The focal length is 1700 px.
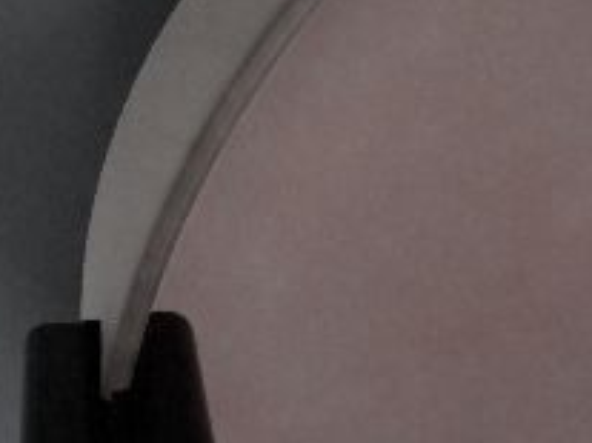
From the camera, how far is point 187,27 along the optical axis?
0.138 metres

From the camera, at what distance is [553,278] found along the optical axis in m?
0.179

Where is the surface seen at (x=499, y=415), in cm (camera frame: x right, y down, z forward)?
(2.1, 2.0, 18.2)

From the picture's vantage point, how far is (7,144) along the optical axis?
170 millimetres

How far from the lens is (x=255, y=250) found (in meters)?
0.165

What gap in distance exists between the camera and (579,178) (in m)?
0.176

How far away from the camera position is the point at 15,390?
0.179 metres

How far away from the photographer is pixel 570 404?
0.185m

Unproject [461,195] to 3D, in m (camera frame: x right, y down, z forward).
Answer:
(0.016, -0.003, 0.171)

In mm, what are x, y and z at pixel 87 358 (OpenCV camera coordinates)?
(-15, 10, 121)

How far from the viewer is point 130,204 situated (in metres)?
0.128

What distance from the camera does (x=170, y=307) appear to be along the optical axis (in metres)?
0.163

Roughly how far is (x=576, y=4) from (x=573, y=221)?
0.074ft
